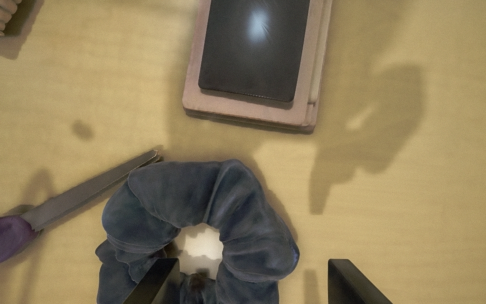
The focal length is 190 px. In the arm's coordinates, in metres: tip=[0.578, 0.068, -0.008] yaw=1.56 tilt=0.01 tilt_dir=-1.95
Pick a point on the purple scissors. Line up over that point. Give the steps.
Purple scissors: pixel (19, 229)
Spot straight below the gripper: (250, 258)
Error right in the image ~ -0.122 m
Error up in the image ~ 0.008 m
Image right, in the arm's axes = (cos(yaw), sin(yaw)) = (cos(1.56), sin(1.56)) = (0.011, 1.000)
Image up, in the arm's axes = (-sin(yaw), cos(yaw)) = (-1.000, 0.011)
Move = error right * image right + error up * image up = -0.122 * (0.011, 1.000) + 0.008 * (-1.000, 0.011) = (-0.009, -0.122) m
New position = tip + move = (0.578, 0.068) + (-0.009, -0.122) = (0.569, -0.054) m
Distance to move = sqrt((-0.009)**2 + (-0.122)**2) = 0.122 m
Lined up to begin with (within 0.02 m)? 0.122 >= 0.02, so no
